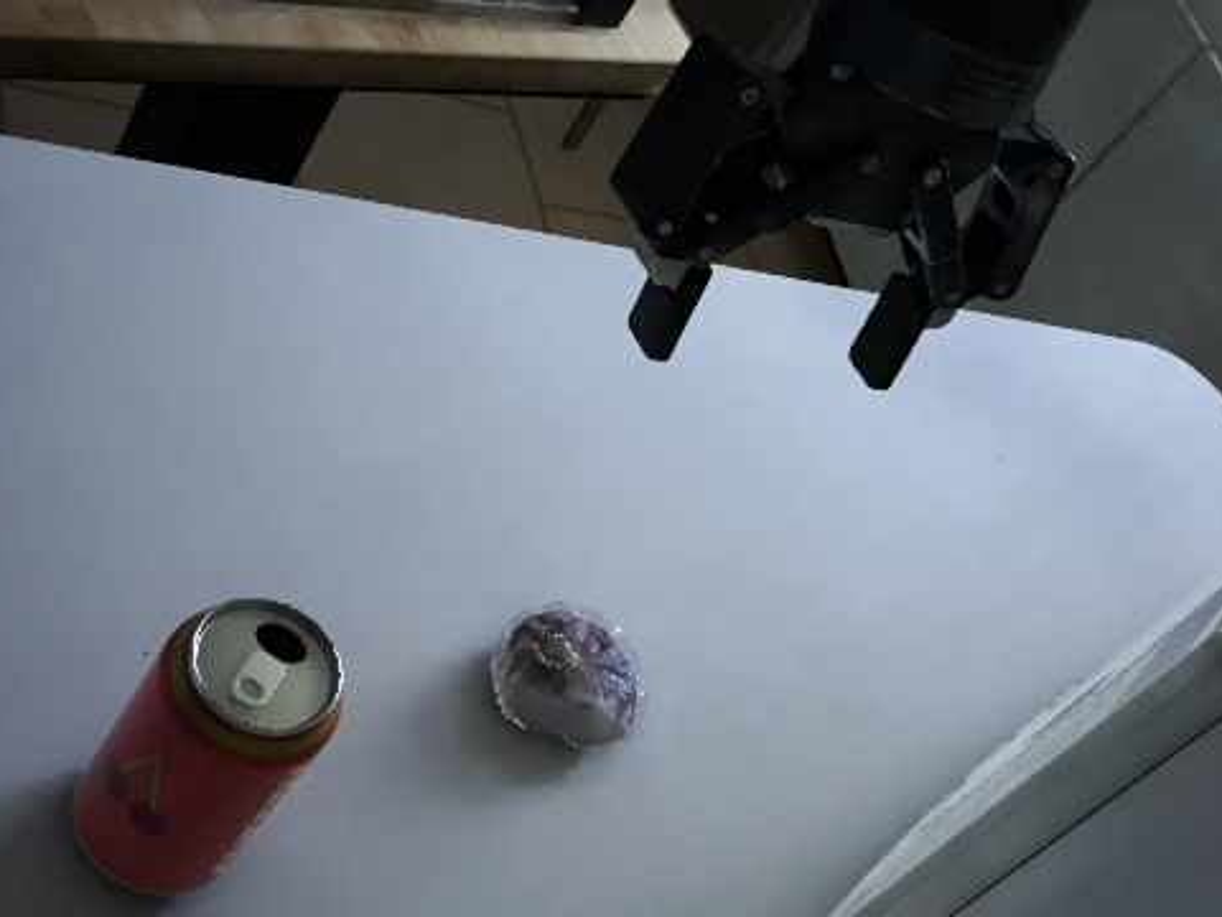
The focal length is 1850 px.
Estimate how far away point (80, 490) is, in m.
0.79
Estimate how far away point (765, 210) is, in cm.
55.9
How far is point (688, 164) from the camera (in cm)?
53.9
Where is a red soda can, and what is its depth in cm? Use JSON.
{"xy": [266, 683], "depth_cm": 63.8}
